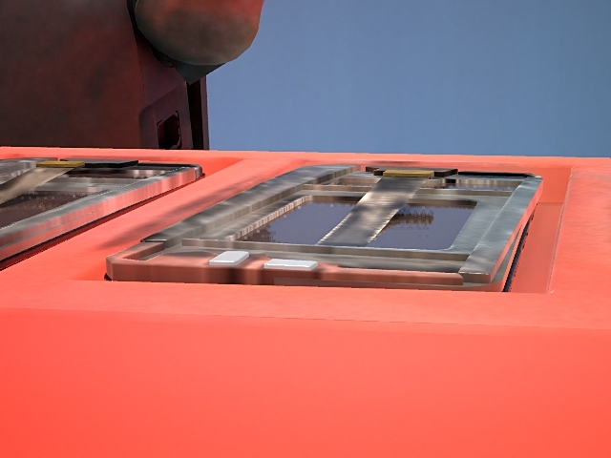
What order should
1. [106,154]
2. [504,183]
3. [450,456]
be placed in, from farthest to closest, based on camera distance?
1. [106,154]
2. [504,183]
3. [450,456]

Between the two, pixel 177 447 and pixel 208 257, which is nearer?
pixel 177 447

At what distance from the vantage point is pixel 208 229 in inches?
9.07

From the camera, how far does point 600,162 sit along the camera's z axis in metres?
0.331

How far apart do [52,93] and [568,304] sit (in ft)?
1.598

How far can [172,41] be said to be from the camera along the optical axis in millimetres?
591

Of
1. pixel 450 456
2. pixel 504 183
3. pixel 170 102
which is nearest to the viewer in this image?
pixel 450 456

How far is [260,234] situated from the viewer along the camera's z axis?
233 mm

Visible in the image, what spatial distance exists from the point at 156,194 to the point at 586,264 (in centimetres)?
14.3

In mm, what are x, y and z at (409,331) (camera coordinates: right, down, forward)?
(15, 15, 156)

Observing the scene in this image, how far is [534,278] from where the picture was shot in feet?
0.771

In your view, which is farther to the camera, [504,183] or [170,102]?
[170,102]

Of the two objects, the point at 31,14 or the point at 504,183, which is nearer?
the point at 504,183

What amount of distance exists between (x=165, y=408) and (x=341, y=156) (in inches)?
7.65

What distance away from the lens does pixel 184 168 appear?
33.0 centimetres

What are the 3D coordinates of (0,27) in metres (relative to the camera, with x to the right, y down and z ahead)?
(-0.175, -0.116, 0.604)

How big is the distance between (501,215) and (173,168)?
139mm

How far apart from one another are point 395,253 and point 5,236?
80 mm

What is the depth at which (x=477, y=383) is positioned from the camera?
0.509ft

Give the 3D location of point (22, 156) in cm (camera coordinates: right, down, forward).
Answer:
(-9.9, -2.5, 36.8)

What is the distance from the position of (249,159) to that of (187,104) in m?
0.353

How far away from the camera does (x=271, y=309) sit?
167 mm

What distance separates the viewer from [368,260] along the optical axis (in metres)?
0.199
